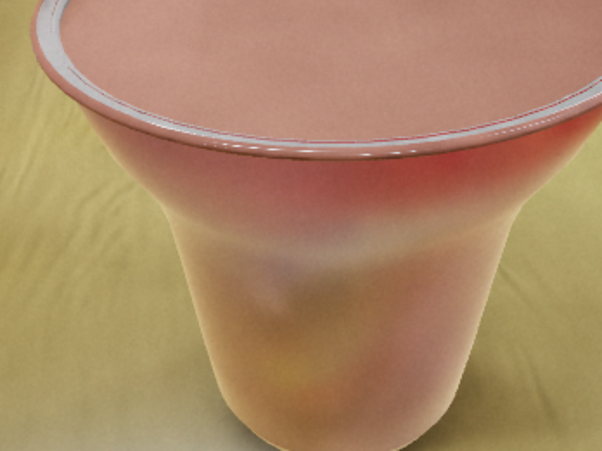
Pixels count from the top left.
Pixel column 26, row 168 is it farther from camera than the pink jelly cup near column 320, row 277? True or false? true
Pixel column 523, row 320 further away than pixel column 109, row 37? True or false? true
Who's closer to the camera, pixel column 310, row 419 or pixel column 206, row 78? pixel column 206, row 78
